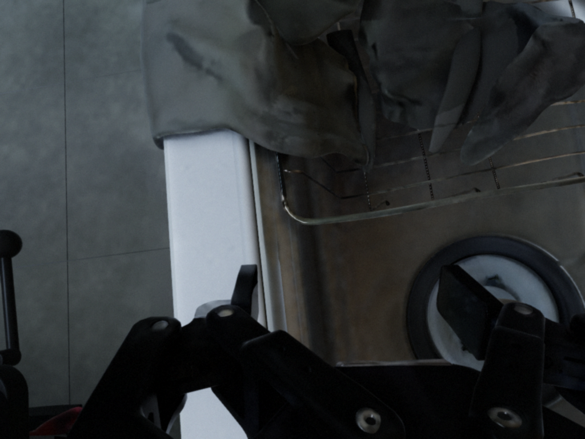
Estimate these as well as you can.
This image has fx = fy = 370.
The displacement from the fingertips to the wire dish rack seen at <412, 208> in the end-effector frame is 5.7 centimetres to the right, 1.1 centimetres up and 7.5 centimetres forward.
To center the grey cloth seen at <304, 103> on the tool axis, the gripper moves 1.0 centimetres to the left and 7.6 centimetres up.
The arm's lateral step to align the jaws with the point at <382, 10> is 6.2 centimetres to the right.
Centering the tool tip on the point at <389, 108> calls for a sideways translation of 7.8 centimetres to the right.
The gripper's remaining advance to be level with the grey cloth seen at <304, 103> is 13.1 centimetres.
